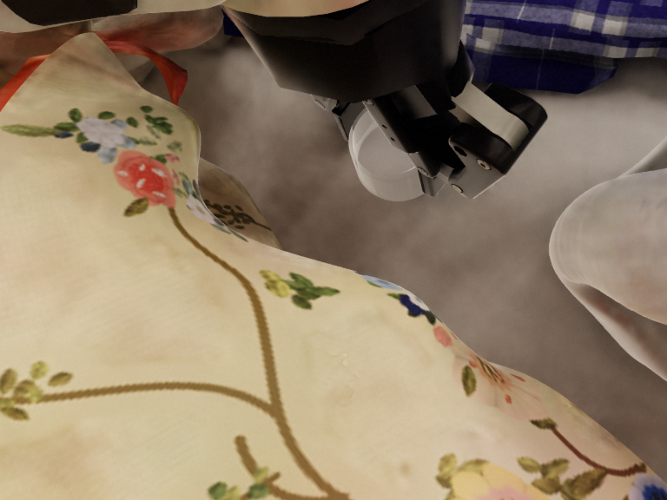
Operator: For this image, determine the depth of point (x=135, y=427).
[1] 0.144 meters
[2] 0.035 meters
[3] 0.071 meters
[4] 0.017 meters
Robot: 1
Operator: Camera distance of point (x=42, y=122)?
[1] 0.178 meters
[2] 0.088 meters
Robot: 1
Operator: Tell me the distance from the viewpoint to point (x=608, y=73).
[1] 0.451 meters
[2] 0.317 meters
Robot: 2
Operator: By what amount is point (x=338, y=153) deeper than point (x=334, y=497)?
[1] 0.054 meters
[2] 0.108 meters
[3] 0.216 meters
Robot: 3
